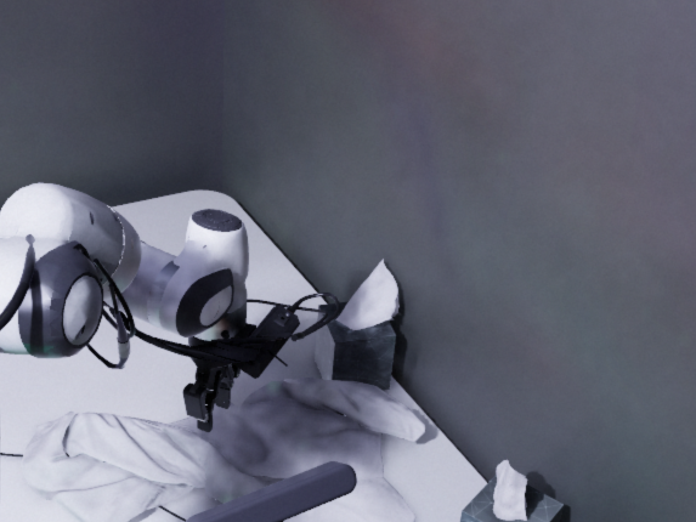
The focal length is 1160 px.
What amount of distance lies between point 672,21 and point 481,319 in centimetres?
64.4

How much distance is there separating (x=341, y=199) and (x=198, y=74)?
1.764 feet

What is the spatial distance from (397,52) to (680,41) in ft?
2.073

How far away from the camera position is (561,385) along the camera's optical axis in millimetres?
1670

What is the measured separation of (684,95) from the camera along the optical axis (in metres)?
1.327

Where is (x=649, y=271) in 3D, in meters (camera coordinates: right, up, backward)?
(0.378, -0.013, -1.448)

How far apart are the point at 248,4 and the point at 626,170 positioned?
3.650 feet

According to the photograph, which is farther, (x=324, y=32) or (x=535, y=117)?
(x=324, y=32)

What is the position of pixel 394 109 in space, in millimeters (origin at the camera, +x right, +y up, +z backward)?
(76, 249, -1914)

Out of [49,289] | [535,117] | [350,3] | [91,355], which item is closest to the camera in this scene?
[49,289]

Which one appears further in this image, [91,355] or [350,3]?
[91,355]

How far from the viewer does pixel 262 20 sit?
2283 mm

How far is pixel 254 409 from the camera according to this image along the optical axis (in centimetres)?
190.7

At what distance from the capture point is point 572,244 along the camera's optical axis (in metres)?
1.573

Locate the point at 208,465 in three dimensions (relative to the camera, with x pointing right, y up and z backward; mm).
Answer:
(-216, -317, -1805)

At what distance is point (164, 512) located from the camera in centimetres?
179.2

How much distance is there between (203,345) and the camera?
156.7 cm

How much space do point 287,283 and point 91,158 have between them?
0.522 metres

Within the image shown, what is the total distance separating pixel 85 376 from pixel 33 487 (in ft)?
0.944

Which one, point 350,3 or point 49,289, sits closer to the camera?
point 49,289

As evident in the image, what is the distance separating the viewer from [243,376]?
81.46 inches

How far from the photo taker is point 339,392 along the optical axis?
192.3cm

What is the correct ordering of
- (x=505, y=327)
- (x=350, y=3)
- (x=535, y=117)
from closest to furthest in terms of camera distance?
(x=535, y=117), (x=505, y=327), (x=350, y=3)
